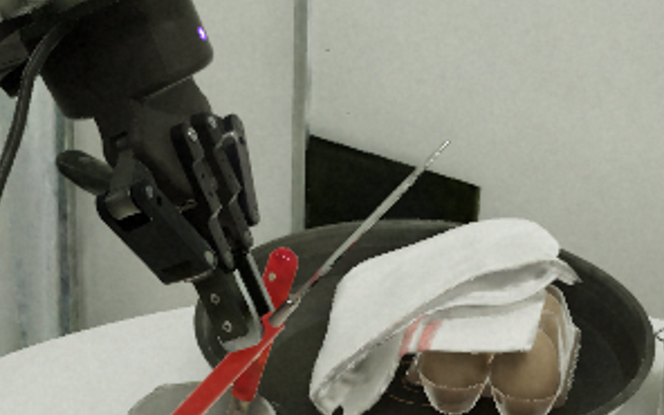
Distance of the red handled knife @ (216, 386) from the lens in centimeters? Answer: 65.9
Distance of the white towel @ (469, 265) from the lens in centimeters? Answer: 91.3
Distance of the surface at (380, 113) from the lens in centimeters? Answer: 132.3
